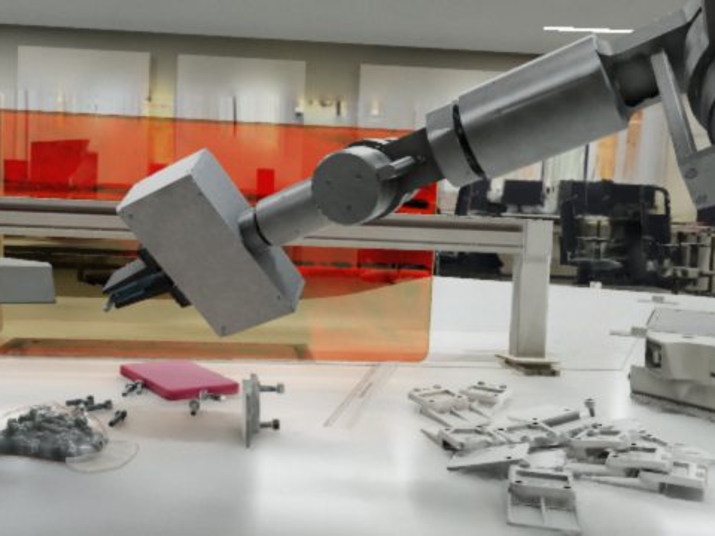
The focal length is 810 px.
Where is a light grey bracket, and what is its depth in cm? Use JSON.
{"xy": [532, 499], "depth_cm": 55.8}
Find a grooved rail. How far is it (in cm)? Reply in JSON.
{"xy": [662, 393], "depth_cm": 85.8}
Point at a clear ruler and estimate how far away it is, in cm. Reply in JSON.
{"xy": [370, 384], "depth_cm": 90.7}
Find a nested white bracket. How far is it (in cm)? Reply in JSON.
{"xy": [693, 475], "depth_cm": 59.2}
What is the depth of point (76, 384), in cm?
86.5
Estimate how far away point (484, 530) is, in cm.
51.6
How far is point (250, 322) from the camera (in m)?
0.712
